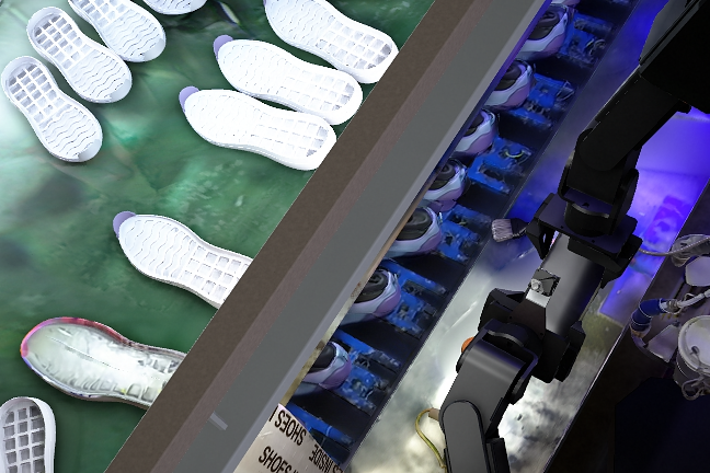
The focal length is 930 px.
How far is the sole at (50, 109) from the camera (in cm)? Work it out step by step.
Actual size ≈ 6.6 cm
Edge pixels: (33, 127), (66, 95)
Size in pixels = √((66 − 33)² + (127 − 95)²) = 46 px
Distance from the camera = focal length × actual size / size in pixels = 930 × 6.6 / 46 = 133.4 cm
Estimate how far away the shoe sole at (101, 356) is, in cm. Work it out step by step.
Actual size ≈ 9.1 cm
Edge pixels: (86, 399), (111, 328)
Size in pixels = √((111 − 86)² + (399 − 328)²) = 75 px
Distance from the camera = focal length × actual size / size in pixels = 930 × 9.1 / 75 = 112.8 cm
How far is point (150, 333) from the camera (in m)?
1.143
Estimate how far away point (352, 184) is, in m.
0.684
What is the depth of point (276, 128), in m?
1.215
